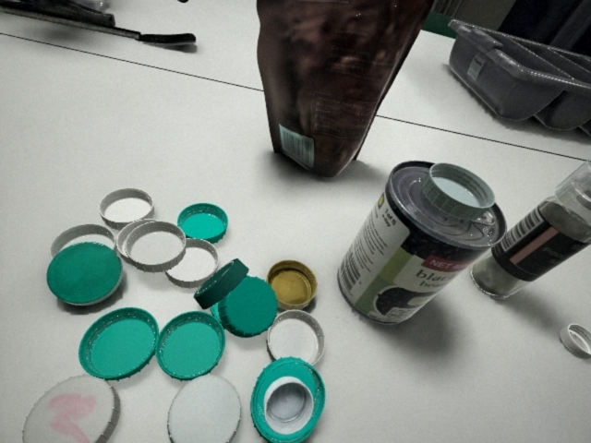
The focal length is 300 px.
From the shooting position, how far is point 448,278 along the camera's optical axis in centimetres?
18.7

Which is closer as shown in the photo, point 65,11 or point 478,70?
point 65,11

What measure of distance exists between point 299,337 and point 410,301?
82mm

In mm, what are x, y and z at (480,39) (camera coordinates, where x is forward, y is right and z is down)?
(613, 382, -376)

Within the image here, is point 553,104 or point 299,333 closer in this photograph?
point 299,333

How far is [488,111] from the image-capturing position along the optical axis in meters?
0.63

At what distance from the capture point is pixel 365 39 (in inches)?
10.13

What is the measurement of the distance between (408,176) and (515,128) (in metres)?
0.57

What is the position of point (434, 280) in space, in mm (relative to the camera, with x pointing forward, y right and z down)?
(186, 87, 37)

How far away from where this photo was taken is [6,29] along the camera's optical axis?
414 mm

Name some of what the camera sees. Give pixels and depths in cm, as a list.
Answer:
- white cap [133,205]: 25.9 cm
- grey cutlery tray [501,57]: 55.8 cm
- green ring cap [297,368]: 17.7 cm

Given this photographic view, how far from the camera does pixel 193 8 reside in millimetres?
655

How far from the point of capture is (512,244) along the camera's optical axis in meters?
0.25

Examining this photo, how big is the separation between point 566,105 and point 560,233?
0.57 meters

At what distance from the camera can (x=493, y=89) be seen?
60.0cm

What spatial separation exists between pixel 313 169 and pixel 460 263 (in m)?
0.20

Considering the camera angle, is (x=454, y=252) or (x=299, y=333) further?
(x=299, y=333)

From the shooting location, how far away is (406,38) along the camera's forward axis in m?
0.27
